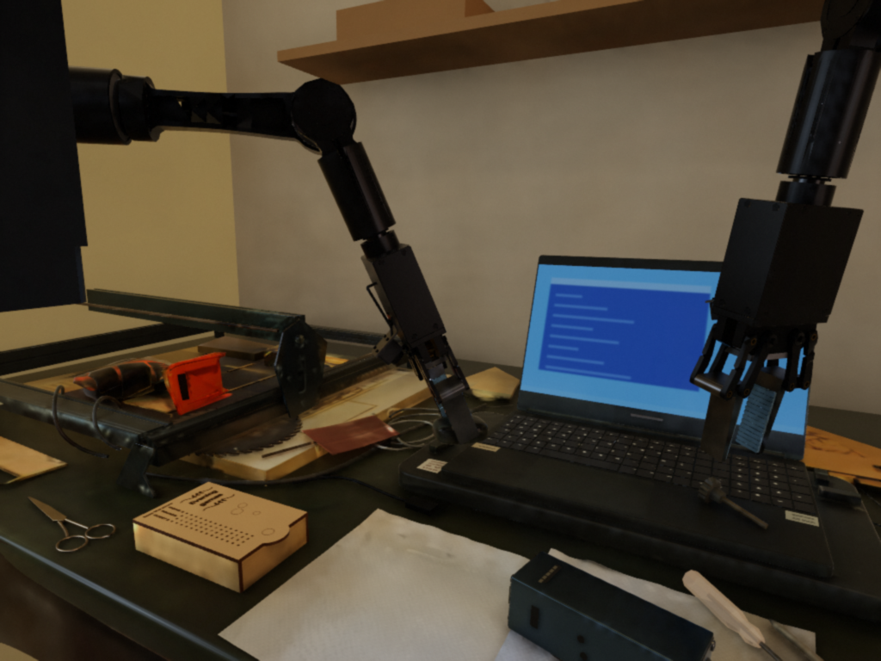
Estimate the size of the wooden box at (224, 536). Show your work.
True size ≈ 14.1 cm
Edge pixels: (145, 513), (288, 556)
Size in pixels = √((288 - 145)² + (556 - 513)²) = 149 px
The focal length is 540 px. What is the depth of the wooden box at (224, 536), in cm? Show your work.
Depth = focal length × true size / size in pixels = 540 × 14.1 / 149 = 51.1 cm
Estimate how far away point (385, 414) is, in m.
0.82
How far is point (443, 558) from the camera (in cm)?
48.0
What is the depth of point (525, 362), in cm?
79.5
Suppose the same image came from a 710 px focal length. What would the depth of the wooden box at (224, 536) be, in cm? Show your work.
Depth = focal length × true size / size in pixels = 710 × 14.1 / 149 = 67.2 cm
